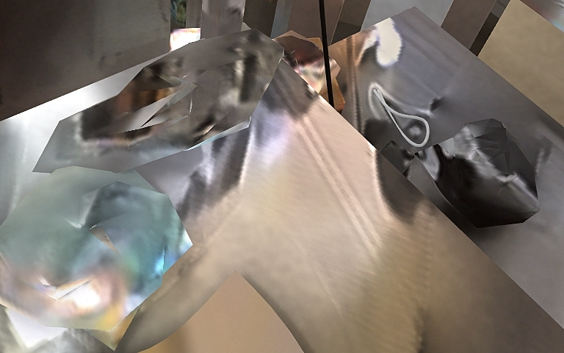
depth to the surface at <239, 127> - 459 millimeters
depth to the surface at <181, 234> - 386 millimeters
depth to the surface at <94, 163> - 405 millimeters
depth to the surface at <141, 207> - 382 millimeters
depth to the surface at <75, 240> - 354 millimeters
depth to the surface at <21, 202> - 373 millimeters
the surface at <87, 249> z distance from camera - 354 millimeters
